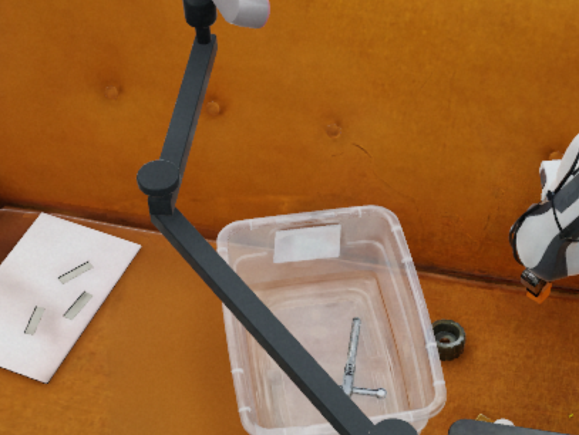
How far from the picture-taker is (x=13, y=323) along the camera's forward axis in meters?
1.911

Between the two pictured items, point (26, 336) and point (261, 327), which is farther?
point (26, 336)

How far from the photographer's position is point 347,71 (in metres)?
1.880

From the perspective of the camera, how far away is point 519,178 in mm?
1847

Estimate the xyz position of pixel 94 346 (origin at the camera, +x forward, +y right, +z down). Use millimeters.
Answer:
(1889, -293, 194)

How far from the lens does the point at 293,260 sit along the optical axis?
191.8 cm

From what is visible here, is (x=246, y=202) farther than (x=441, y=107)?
Yes

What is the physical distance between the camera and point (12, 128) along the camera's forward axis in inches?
80.36

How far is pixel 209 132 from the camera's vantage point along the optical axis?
195.9 centimetres

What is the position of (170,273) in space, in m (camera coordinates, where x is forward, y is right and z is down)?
(1.993, -0.190, 0.089)

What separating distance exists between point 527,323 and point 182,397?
1.751 ft

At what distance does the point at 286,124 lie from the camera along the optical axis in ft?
6.298

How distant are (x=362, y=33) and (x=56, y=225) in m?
0.597

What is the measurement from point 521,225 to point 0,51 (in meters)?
0.909

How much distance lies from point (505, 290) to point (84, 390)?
666 millimetres

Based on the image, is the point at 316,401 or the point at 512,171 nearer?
the point at 316,401

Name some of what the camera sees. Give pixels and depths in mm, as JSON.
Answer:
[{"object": "white rectangular panel", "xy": [67, 246], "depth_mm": 2022}]

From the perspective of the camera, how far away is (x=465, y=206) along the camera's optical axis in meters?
1.882
